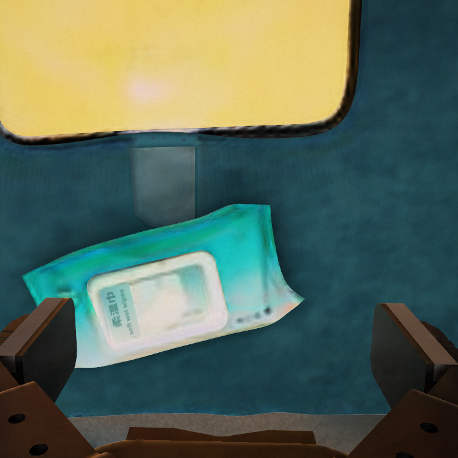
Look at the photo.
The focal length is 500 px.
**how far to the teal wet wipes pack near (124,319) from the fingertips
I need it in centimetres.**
Around 26.0 centimetres

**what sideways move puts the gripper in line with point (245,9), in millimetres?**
15 millimetres right

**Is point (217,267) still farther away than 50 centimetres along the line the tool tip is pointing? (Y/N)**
N

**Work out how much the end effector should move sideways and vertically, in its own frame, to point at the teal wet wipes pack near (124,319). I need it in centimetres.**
7.8 centimetres left and 10.0 centimetres down

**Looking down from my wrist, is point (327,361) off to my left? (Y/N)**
N

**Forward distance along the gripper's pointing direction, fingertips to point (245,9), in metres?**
Around 0.272 metres

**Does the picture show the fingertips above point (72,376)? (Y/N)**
Y

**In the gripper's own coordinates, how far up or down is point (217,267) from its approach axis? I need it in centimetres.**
5.8 centimetres down

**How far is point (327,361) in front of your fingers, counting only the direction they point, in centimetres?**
Around 27.7 centimetres

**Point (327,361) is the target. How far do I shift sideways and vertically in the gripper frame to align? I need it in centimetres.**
9.3 centimetres right and 16.1 centimetres down

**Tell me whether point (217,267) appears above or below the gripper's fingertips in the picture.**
Above

